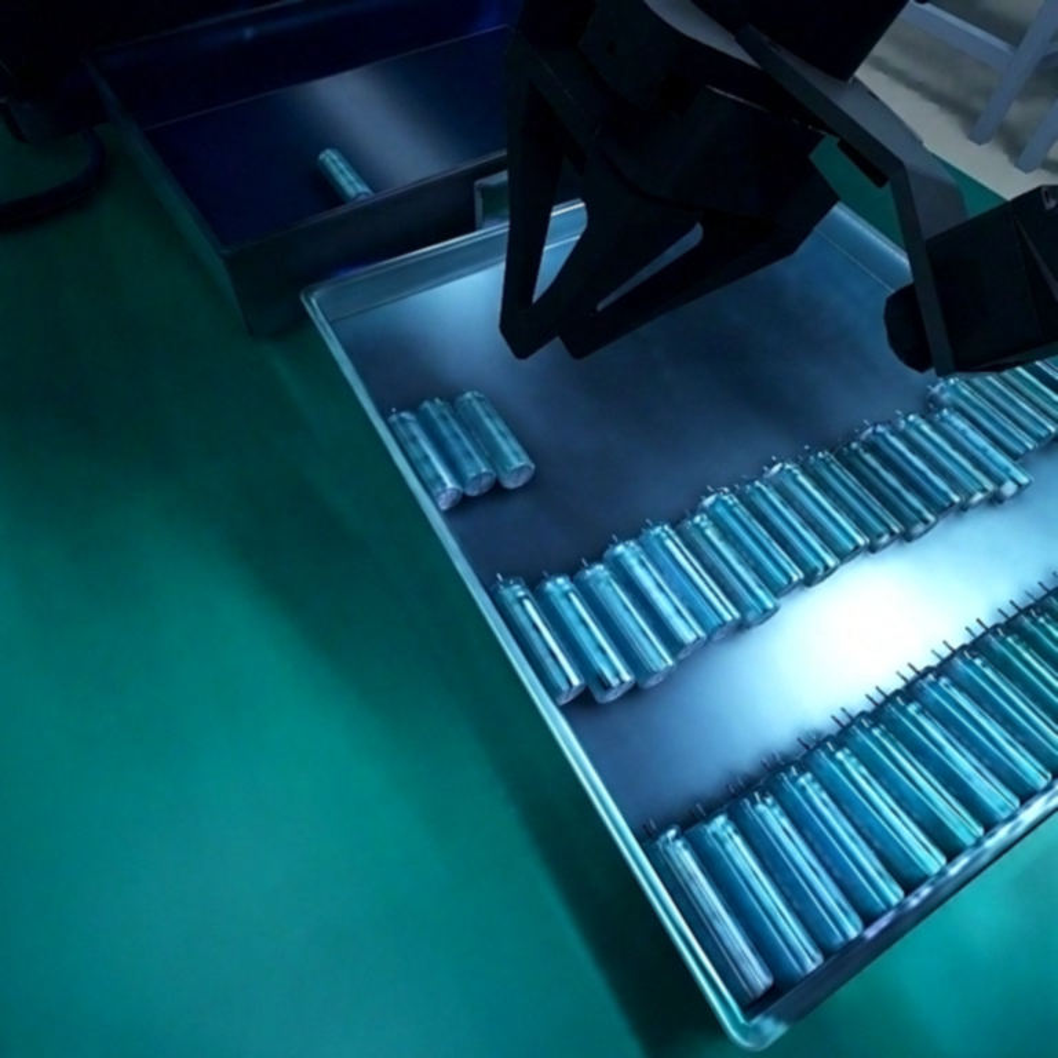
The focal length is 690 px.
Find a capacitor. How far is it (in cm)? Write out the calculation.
Position in the image: (492, 431)
Opposite edges: (463, 392), (523, 483)
Span in pixels = sqrt((523 - 463)^2 + (483 - 392)^2) = 109 px
True span: about 4.2 cm
Distance = focal length * true span / span in pixels = 690 * 4.2 / 109 = 26.6 cm
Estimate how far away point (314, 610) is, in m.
0.228
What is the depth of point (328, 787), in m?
0.199
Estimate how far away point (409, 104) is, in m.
0.392
